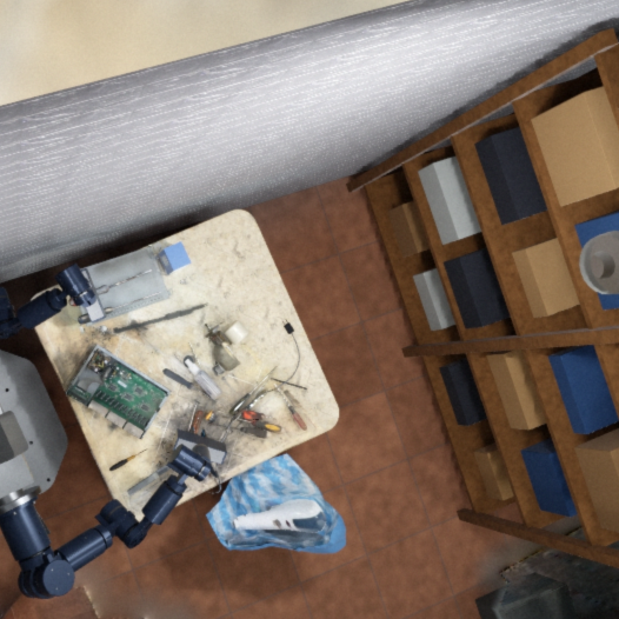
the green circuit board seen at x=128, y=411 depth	3.17 m
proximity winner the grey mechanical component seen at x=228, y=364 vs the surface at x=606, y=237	the surface at x=606, y=237
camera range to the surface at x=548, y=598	4.02 m
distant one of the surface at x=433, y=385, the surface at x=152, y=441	the surface at x=433, y=385
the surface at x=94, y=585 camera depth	3.76 m
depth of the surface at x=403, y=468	4.15 m
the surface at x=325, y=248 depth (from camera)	4.13 m
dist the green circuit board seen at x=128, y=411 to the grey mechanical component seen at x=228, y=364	0.35 m
